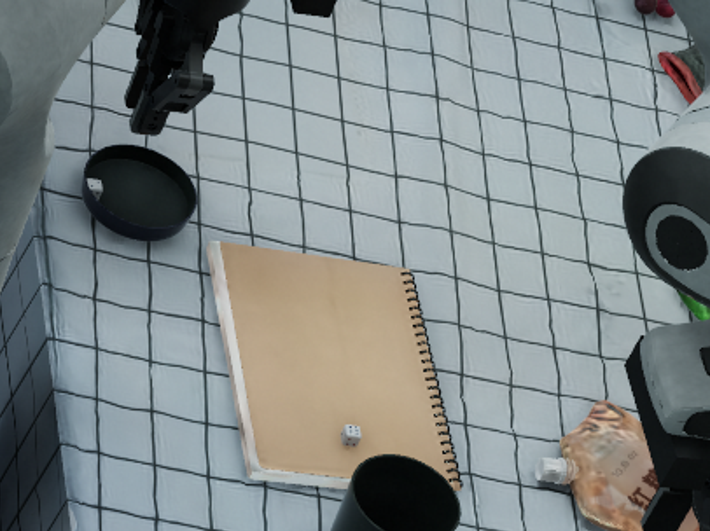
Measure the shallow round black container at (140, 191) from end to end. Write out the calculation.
Actual size ≈ 8.3 cm
Endpoints: (85, 167), (190, 219)
Size in pixels = √((190 - 85)² + (219 - 167)²) = 117 px
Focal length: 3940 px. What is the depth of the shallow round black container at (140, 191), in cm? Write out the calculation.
Distance from the camera = focal length × actual size / size in pixels = 3940 × 8.3 / 117 = 279.5 cm
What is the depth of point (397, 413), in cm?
267.0
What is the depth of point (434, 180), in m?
2.859
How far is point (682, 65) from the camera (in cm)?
304.4
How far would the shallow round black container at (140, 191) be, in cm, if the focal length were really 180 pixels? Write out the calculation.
Distance from the camera = focal length × actual size / size in pixels = 180 × 8.3 / 117 = 12.8 cm
